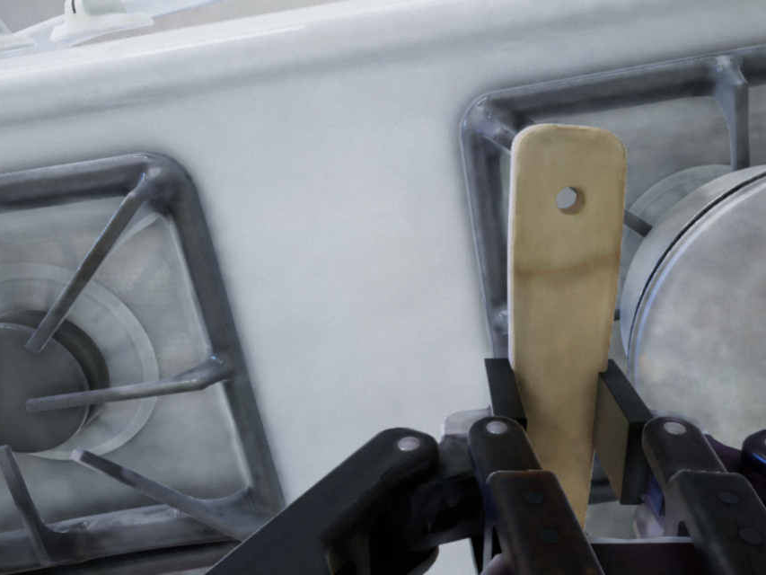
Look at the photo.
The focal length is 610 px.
### Could you tell me how far to the left or right the stove knob at [89, 13] is from the fingers (centimeters)?
22.1 cm to the left

### my fingertips and the stove grate at [557, 99]: how far apart (centimeters)?
17.6 cm

### How far does the hand need to go straight ahead to be even with the stove knob at [89, 13] (centimeters)?
21.1 cm

### To get the stove knob at [89, 13] straight ahead of the gripper, up or down in its camera view?
Up

